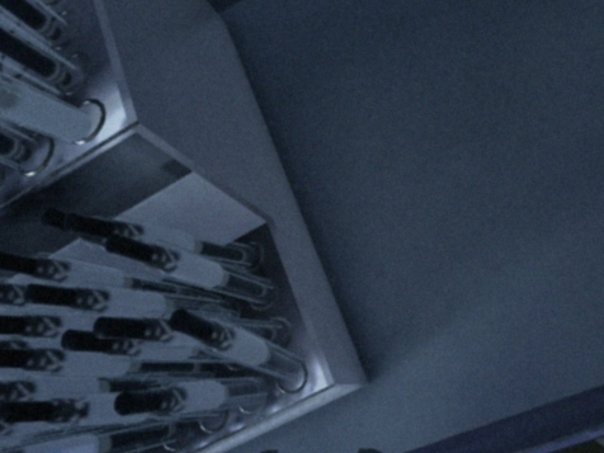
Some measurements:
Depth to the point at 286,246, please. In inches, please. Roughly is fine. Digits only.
9
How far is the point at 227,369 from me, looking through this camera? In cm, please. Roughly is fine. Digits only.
22
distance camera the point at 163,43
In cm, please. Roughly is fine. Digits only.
20
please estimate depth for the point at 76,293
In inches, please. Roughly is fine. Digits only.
6
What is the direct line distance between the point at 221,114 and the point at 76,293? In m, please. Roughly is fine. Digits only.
0.11
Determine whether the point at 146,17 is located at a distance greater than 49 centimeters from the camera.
no
